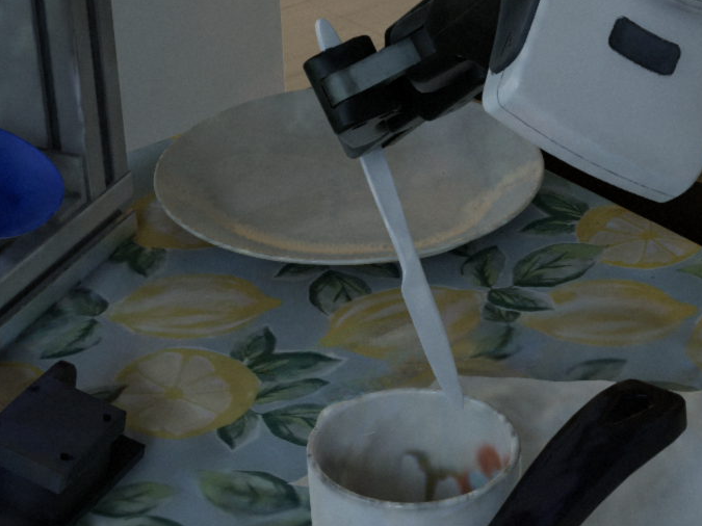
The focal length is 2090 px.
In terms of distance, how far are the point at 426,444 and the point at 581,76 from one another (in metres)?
0.317

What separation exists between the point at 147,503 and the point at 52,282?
0.626ft

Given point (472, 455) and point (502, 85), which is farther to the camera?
point (472, 455)

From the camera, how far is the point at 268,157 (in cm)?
123.3

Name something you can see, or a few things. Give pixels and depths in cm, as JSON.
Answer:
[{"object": "black saucepan", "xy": [601, 425], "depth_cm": 79.1}, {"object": "blue ladle", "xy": [1, 194], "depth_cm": 107.7}, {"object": "white plastic knife", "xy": [445, 364], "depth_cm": 78.8}]

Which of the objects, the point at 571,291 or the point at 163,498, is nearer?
the point at 163,498

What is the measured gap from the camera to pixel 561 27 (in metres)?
0.566

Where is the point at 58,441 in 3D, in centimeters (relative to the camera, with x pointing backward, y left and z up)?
(-91.7, 12.8, -7.8)

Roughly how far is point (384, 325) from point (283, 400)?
8.5 cm

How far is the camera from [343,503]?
78.7cm

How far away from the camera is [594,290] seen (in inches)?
43.51

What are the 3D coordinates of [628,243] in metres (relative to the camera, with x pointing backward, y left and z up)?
(-1.148, -0.153, 0.011)

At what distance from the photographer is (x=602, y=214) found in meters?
1.179

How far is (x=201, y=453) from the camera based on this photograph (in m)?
0.986

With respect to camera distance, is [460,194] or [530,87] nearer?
[530,87]

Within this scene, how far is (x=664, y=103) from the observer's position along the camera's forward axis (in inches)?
22.67

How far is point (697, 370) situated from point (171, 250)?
1.004 feet

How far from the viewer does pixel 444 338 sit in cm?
78.8
